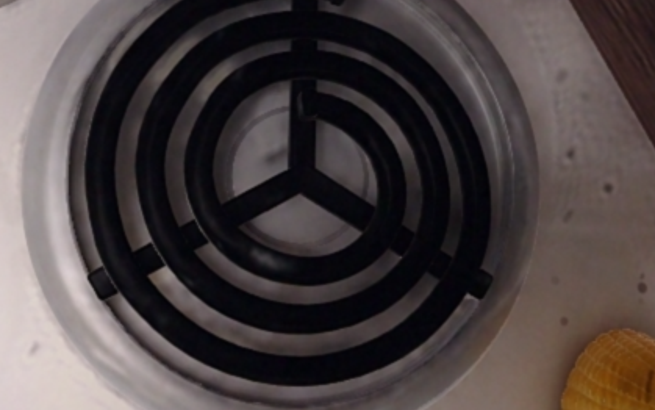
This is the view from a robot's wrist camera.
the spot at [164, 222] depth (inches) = 7.7
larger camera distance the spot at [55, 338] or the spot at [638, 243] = spot at [638, 243]
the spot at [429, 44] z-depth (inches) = 9.0
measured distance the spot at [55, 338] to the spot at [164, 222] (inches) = 1.6
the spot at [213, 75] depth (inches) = 8.4
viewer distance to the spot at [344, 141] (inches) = 8.6
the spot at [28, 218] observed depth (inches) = 7.8
